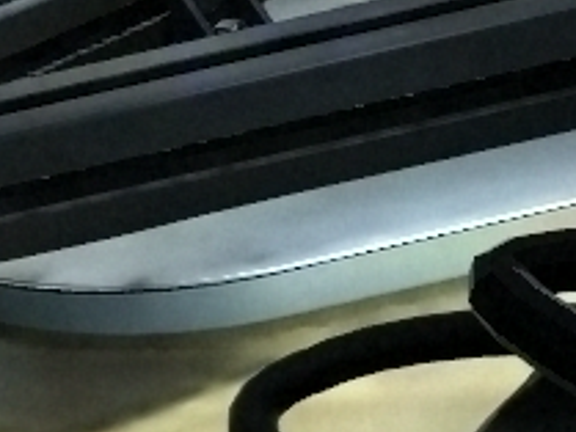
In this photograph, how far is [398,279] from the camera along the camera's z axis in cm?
14.6

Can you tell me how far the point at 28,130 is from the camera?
143mm

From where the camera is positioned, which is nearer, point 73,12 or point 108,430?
point 108,430

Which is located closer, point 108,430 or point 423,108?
point 108,430

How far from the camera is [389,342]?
0.344 feet

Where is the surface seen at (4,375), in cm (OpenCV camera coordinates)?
(-5.1, 2.9, 15.1)

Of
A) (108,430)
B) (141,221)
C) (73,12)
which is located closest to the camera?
(108,430)

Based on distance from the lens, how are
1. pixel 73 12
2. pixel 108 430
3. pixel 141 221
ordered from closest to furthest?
1. pixel 108 430
2. pixel 141 221
3. pixel 73 12

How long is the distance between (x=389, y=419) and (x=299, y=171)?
0.048 metres

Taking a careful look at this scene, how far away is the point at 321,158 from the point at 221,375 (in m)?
0.042

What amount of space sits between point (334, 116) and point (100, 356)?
61 mm

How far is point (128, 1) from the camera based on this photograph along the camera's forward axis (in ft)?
0.722

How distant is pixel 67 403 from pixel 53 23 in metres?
0.105

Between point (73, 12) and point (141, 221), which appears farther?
point (73, 12)

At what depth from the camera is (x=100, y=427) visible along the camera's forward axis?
136mm

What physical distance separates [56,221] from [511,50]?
0.276ft

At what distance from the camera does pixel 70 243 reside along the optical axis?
155 millimetres

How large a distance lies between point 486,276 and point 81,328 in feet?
0.299

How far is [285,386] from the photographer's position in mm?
103

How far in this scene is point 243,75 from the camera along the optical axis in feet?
0.484

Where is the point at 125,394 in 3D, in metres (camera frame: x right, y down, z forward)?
(-0.027, 0.030, 0.142)

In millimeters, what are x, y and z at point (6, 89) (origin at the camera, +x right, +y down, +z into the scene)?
(-53, -24, 160)

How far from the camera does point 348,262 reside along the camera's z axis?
0.468ft
